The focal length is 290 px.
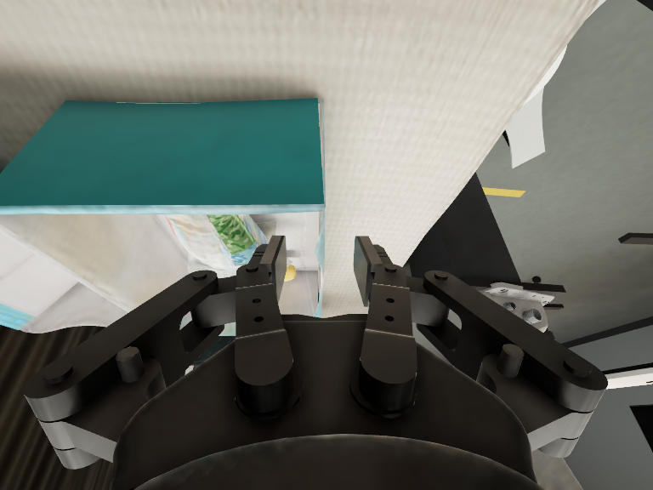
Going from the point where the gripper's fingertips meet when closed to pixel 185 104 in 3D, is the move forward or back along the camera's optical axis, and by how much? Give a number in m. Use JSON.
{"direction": "forward", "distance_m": 0.055}

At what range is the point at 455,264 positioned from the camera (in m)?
0.523

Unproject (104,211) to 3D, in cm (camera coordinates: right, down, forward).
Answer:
(-12.4, -1.9, 15.9)

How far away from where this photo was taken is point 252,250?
0.290 metres

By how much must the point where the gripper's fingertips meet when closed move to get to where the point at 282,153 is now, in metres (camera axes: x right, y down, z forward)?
(-0.024, -0.064, 0.026)

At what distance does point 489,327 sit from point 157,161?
194mm

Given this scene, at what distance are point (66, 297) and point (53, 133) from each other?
33.6 cm

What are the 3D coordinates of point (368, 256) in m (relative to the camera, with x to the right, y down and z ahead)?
(0.019, 0.005, 0.129)

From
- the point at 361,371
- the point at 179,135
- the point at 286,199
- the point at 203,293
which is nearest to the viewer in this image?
the point at 361,371

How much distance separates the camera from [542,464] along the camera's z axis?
37.5 centimetres

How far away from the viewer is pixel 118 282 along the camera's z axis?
0.275m

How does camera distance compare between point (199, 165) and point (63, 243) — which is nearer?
point (199, 165)

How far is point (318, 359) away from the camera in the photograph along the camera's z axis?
0.238ft

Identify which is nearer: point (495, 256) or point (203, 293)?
point (203, 293)

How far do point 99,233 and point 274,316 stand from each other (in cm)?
24.9

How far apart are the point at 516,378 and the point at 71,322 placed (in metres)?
0.534

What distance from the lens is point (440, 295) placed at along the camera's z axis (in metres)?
0.103

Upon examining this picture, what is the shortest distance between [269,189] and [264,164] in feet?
0.068

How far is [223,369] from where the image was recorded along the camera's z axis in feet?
0.226

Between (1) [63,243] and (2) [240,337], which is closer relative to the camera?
(2) [240,337]

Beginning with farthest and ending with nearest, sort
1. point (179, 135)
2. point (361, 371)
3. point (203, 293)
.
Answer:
point (179, 135)
point (203, 293)
point (361, 371)

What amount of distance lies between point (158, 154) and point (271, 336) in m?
0.166

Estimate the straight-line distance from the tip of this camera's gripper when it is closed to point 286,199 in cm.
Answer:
3.8

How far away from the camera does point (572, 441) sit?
7.1 centimetres

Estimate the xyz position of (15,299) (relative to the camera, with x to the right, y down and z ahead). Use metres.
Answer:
(-0.395, 0.069, 0.364)

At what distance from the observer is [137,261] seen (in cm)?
30.1

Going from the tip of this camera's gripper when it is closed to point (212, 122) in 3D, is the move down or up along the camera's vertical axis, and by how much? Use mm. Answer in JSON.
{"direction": "up", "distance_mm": 90}
